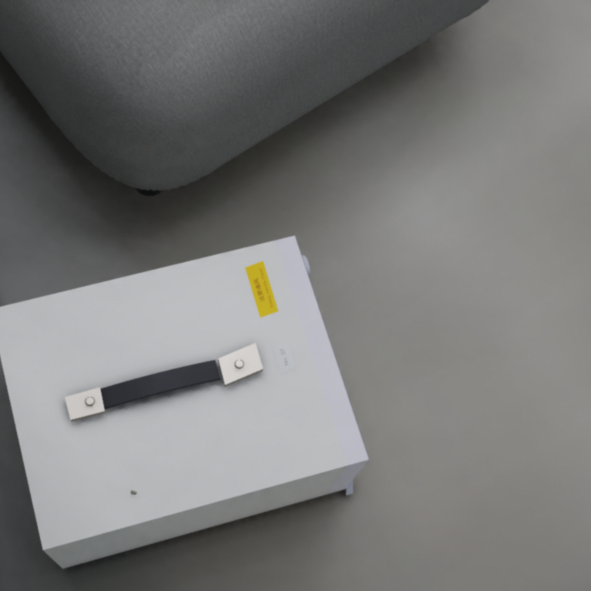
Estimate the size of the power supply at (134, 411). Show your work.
Real span ≈ 31.9 cm
Endpoints: (18, 440), (337, 363)
Span in the image = √((337 − 18)² + (440 − 363)²) = 328 px
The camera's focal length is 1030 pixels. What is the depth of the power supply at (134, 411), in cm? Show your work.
Distance = focal length × real span / span in the image = 1030 × 31.9 / 328 = 100.2 cm
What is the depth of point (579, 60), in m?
1.378
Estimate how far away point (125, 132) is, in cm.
102.3
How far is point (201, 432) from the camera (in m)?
1.000
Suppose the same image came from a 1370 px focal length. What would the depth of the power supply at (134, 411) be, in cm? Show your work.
Distance = focal length × real span / span in the image = 1370 × 31.9 / 328 = 133.2 cm
